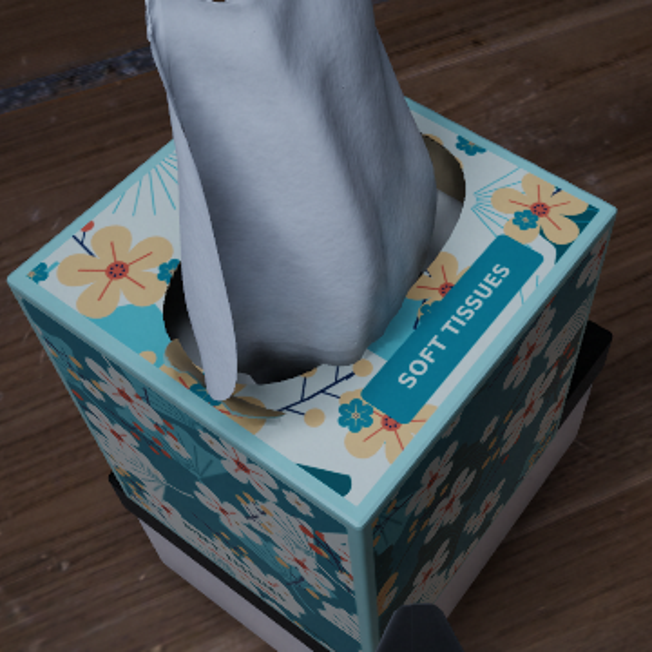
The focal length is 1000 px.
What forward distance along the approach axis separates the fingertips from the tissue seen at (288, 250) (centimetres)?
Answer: about 10.9 centimetres
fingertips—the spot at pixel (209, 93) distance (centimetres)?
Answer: about 11.6 centimetres
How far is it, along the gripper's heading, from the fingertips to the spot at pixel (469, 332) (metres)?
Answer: about 0.131 metres
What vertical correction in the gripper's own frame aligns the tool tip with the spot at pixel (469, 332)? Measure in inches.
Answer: 1.1 inches down
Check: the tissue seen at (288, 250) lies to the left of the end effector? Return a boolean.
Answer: true
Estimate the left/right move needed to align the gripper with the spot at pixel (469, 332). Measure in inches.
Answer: 0.5 inches right
